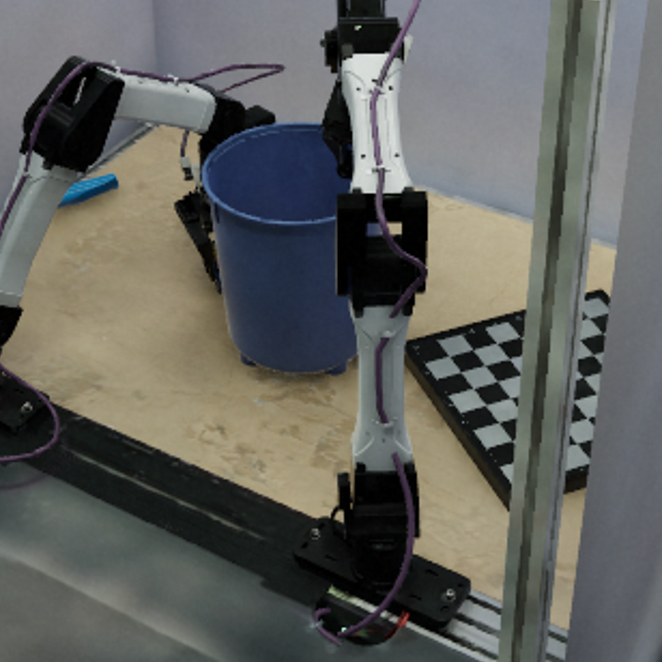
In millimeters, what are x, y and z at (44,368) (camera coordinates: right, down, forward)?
(-391, 51, 1999)

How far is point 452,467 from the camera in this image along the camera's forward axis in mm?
1843

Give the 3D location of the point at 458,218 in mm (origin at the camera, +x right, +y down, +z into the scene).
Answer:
(198, -175, 2273)

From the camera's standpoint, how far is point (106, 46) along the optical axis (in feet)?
7.908

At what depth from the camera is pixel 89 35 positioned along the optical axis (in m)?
2.360

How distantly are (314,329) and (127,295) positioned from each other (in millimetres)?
356

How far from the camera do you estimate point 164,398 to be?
1.948 m

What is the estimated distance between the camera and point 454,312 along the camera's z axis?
2.087 meters

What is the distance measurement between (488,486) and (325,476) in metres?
0.200

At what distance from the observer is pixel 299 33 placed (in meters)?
2.347

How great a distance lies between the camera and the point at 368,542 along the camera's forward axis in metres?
1.631

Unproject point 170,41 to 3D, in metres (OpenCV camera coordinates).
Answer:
(-0.278, -0.501, 2.508)

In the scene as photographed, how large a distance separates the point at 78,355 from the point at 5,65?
500 mm

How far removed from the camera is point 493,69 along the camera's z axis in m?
2.190

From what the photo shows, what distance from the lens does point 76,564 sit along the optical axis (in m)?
1.713
